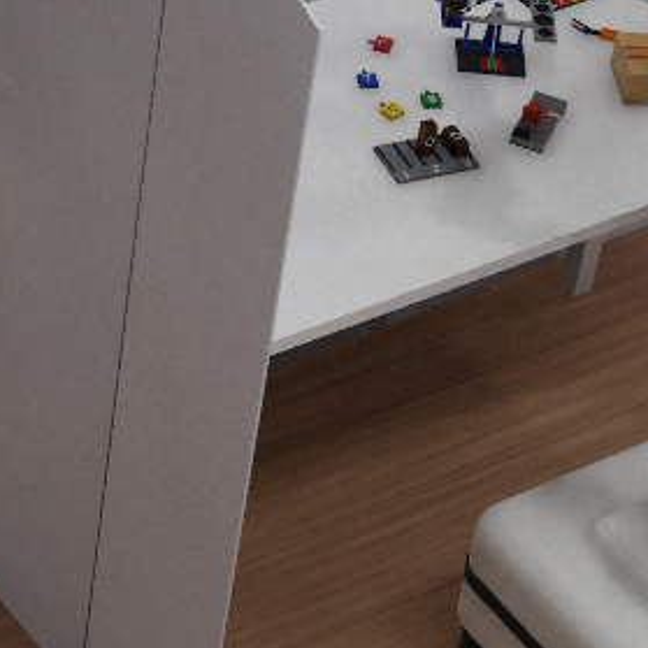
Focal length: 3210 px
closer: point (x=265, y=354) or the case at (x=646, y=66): point (x=265, y=354)
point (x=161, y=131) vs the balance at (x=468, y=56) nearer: point (x=161, y=131)
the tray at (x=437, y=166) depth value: 4.3 m
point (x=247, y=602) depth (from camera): 4.7 m
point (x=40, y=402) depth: 4.3 m
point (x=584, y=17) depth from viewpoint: 4.6 m
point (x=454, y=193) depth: 4.3 m
